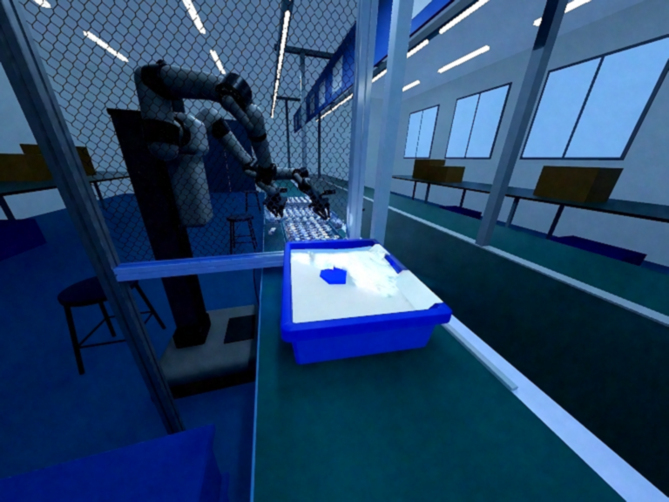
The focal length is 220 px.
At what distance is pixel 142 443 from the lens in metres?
0.427

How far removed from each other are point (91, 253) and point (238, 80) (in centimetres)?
60.8

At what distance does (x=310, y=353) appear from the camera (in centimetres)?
39.6

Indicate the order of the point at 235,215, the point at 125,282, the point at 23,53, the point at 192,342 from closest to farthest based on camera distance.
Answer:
the point at 23,53 < the point at 125,282 < the point at 192,342 < the point at 235,215

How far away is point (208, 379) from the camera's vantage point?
3.398ft

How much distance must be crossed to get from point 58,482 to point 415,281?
2.424ft

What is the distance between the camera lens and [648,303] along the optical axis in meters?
0.623

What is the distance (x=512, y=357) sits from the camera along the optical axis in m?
0.441

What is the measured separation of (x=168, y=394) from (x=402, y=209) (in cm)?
172.4

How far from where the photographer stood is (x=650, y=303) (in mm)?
624

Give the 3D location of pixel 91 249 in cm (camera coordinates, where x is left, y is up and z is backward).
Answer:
(62.3, 0.3, -56.1)

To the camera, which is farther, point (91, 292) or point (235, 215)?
point (235, 215)

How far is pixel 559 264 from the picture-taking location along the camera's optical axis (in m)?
0.856

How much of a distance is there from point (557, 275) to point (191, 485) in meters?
1.142

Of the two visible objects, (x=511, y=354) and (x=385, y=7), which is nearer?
(x=511, y=354)

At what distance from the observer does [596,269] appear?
0.822m

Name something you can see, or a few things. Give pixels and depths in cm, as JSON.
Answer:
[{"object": "grey upright post", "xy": [402, 15], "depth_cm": 59.4}, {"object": "blue crate", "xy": [390, 311], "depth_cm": 43.8}, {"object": "stool", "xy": [70, 298], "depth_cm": 105.0}, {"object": "wire mesh guard", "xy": [48, 113], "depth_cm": 45.0}]

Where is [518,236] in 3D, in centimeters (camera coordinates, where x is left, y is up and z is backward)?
(-99.2, 7.7, -117.5)
